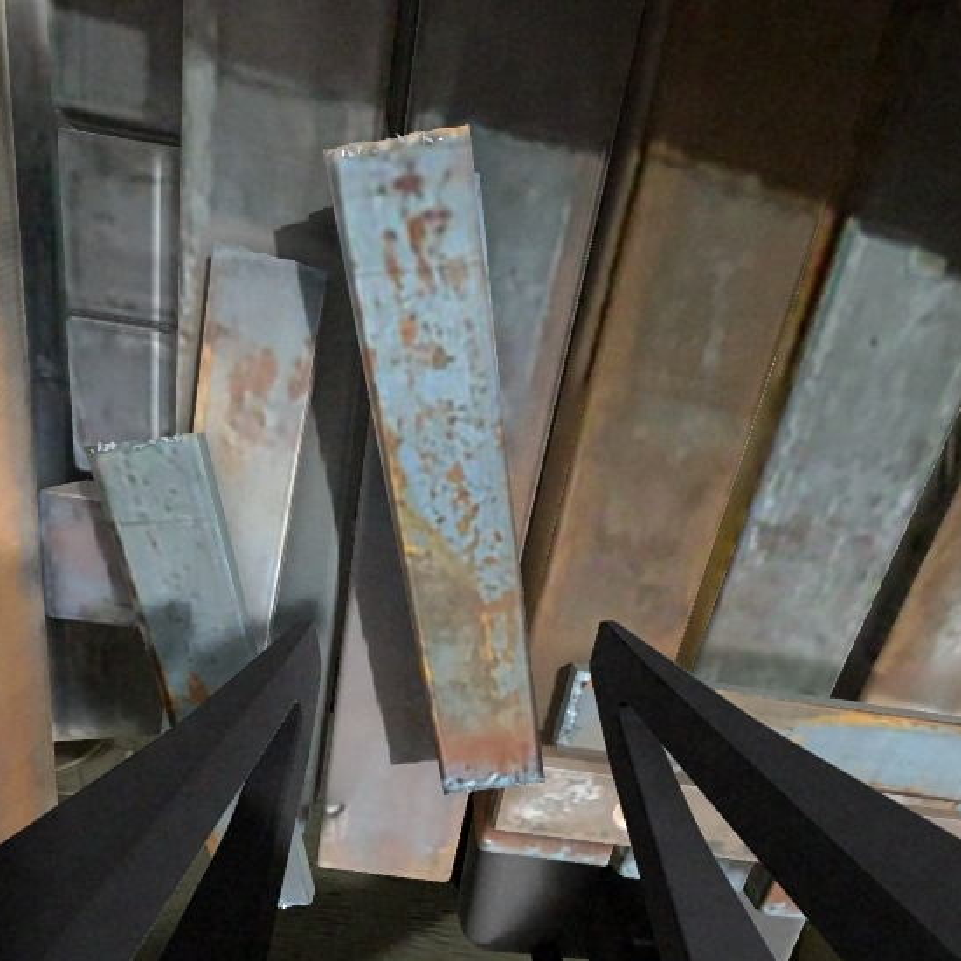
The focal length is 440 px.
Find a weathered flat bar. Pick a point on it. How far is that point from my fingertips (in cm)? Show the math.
Where the fingertips would meet: at (456, 643), depth ≈ 9.1 cm
Weathered flat bar: at (168, 484), depth ≈ 16.6 cm
Forward = object depth − fingertip depth = 16.6 − 9.1 = 7.5 cm
Right of the fingertips ≈ -10.5 cm
Down from the fingertips ≈ -3.8 cm
Total distance = √(forward² + right² + down²) = √(7.5² + (-10.5)² + (-3.8)²) = 13.5 cm
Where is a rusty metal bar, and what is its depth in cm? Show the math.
Location: (441, 490)
Opposite edges: (395, 132), (475, 789)
Size in pixels = √((475 − 395)² + (789 − 132)²) = 662 px
Physical size ≈ 23.0 cm
Distance from the camera = focal length × physical size ÷ size in pixels = 440 × 23.0 ÷ 662 = 15.3 cm
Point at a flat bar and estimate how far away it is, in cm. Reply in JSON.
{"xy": [236, 411], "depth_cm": 16.6}
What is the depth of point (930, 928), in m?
0.032
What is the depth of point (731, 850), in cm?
21.8
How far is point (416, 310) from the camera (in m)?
0.137
